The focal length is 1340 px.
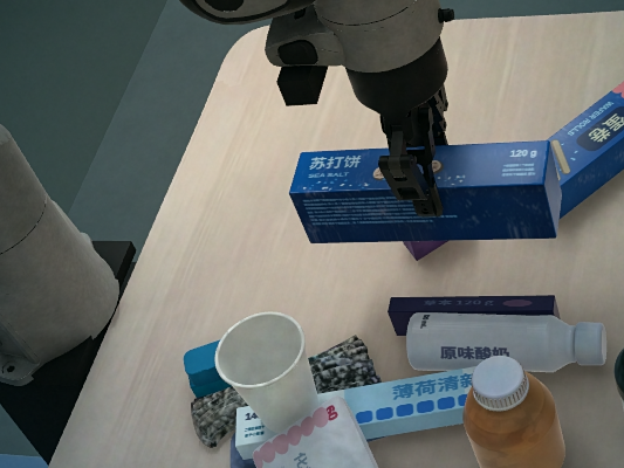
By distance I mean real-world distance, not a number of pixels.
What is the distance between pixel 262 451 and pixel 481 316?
0.216 m

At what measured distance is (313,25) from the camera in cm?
97.4

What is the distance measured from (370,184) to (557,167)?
0.215 m

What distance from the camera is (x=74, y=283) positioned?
1.273 metres

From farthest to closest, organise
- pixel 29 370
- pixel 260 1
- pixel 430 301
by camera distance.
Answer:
pixel 29 370 → pixel 430 301 → pixel 260 1

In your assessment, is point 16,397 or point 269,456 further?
point 16,397

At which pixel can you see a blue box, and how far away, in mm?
[519, 172], 1068 mm

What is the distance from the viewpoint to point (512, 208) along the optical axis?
42.61 inches

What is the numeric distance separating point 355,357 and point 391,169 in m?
0.233

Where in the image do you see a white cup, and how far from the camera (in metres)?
[286,379], 1.069 metres

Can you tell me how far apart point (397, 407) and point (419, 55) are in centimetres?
31.0

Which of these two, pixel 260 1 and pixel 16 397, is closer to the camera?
pixel 260 1

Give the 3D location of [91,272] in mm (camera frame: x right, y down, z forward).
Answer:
(-214, 37, 1298)

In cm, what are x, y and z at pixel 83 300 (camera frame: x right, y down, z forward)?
(-21.9, 6.4, 128.4)

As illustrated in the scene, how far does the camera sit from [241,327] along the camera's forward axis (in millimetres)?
1114

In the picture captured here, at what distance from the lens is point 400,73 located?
981 millimetres

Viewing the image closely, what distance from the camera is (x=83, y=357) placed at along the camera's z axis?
1.283 meters

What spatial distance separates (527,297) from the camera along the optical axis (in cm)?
114.7

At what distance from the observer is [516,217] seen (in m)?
1.089
